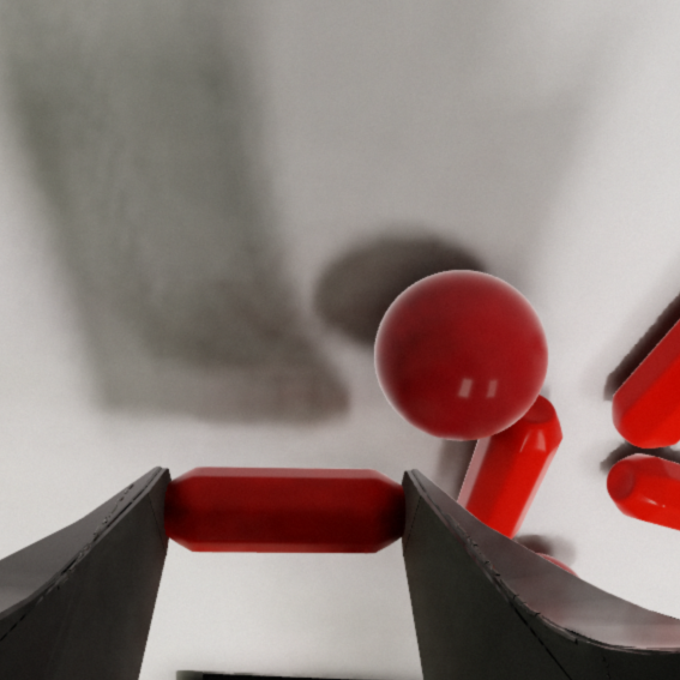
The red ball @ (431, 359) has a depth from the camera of 4.6 inches.
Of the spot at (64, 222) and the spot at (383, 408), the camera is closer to the spot at (64, 222).
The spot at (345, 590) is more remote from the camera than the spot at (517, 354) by 4.4 inches.
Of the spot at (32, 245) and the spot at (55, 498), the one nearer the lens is the spot at (32, 245).
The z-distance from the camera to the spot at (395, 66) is 4.4 inches.
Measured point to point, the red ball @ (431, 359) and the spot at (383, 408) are 2.1 inches apart.
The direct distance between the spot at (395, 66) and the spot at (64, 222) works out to 2.7 inches.
